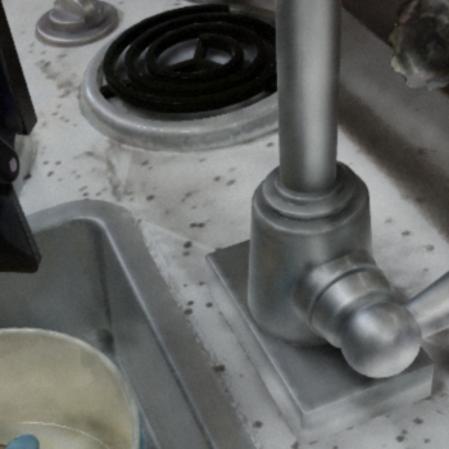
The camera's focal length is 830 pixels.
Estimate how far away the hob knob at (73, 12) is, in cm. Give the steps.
Actual size ≈ 3.5 cm
Opposite edges: (51, 12), (105, 12)
Size in pixels = 105 - 51 = 54 px
Distance from the camera = focal length × actual size / size in pixels = 830 × 3.5 / 54 = 53.8 cm
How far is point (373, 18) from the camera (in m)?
0.474
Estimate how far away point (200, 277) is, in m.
0.353
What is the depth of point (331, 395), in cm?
28.1
